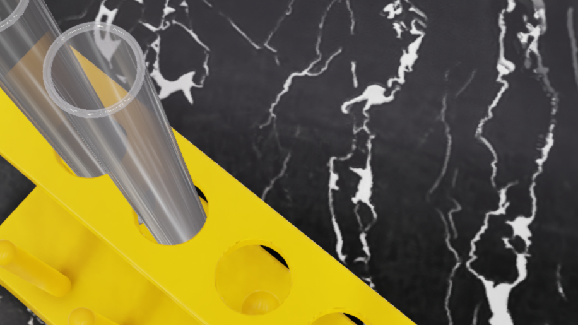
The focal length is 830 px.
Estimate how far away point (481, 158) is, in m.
0.34
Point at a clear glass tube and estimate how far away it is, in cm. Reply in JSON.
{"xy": [80, 64], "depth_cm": 16.2}
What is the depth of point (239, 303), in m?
0.32
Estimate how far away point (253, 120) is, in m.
0.35
